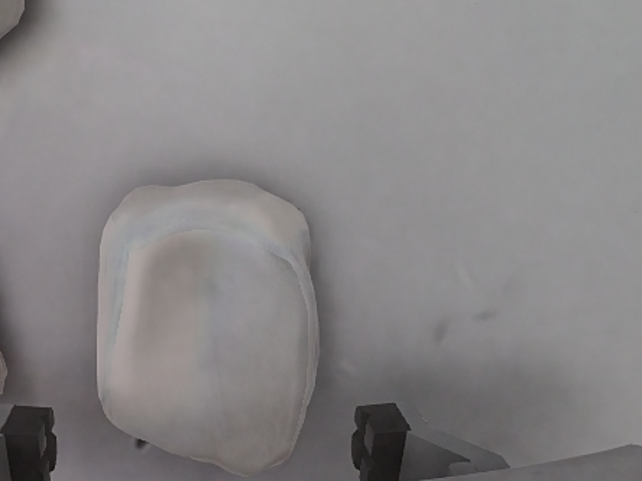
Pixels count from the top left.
Query: Estimate the camera's range to the white rounded block at (208, 354). [cm] Use a full sentence.
Result: Measured from the camera, the white rounded block at (208, 354) is 19.0 cm away.
Query: dist the white rounded block at (208, 354) to pixel (216, 390), in cm? Use a full sentence.
Result: The direct distance between the white rounded block at (208, 354) and pixel (216, 390) works out to 1.1 cm.
Query: Pixel (171, 354) to pixel (258, 426), how far, in cm? Use a full sentence.
Result: Measured in 3D, the distance from pixel (171, 354) to pixel (258, 426) is 3.5 cm.
Query: How far away does pixel (140, 309) sit from the point where this was shot, in cm? Use a full sentence.
Result: The z-distance from the camera to pixel (140, 309) is 16.8 cm.
Query: Any idea how far pixel (258, 357) is from pixel (140, 309), in cm? Use a full sentence.
Result: The estimated distance from pixel (140, 309) to pixel (258, 357) is 4.0 cm.
Query: Checking: how far is pixel (258, 426) from my camera right now, in cm? Use a full sentence.
Result: The depth of pixel (258, 426) is 18.6 cm.
Query: What's the distance between pixel (203, 231) and pixel (284, 292), in cm? Use a full sentence.
Result: From pixel (203, 231) to pixel (284, 292) it is 2.8 cm.
